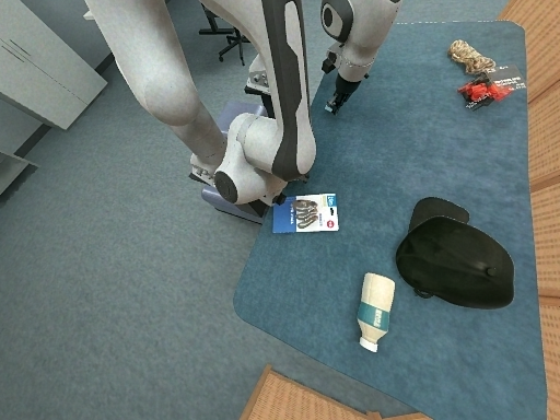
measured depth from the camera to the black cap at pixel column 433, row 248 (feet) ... 1.3
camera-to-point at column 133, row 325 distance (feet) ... 4.1
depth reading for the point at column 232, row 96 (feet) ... 6.4
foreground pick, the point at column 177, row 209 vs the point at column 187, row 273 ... point at column 187, row 273
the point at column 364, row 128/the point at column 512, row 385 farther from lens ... point at column 364, row 128
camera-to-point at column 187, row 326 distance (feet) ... 3.9
